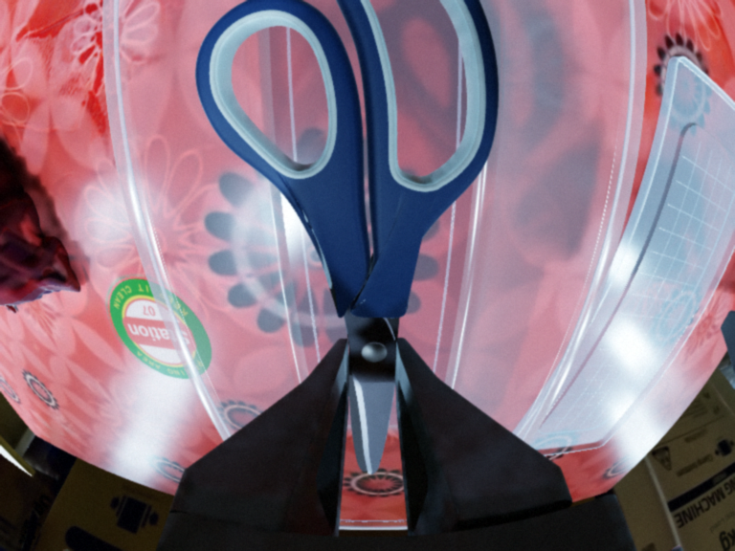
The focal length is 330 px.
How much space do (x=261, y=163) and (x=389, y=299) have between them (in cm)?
5.1

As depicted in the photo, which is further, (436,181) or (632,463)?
(632,463)

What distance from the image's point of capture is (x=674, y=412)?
22.3 cm

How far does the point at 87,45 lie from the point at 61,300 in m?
0.166

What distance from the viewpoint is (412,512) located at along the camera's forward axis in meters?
0.077

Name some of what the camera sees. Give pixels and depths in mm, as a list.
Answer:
- blue handled scissors (341, 203): 80 mm

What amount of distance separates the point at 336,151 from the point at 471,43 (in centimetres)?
4.2

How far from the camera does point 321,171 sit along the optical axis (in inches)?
2.99

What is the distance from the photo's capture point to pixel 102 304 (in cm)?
15.9

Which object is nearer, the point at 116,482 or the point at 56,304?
the point at 56,304

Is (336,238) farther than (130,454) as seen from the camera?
No

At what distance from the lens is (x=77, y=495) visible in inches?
16.66

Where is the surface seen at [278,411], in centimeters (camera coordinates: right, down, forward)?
(-1.8, 2.8, 6.2)

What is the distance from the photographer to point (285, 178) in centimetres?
7.7

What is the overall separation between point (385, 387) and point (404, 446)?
0.096ft

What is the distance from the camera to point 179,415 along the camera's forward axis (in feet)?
0.689

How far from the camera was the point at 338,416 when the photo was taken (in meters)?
0.096

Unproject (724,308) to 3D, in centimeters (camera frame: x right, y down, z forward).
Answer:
(29.3, 2.7, 15.5)
